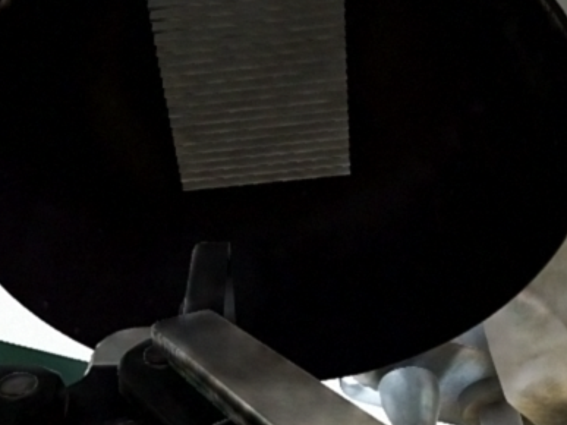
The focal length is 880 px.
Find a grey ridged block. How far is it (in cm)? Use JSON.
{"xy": [216, 35], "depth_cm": 26.2}
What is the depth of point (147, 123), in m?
0.296
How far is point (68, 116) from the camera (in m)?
0.281
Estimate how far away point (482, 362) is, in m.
0.410
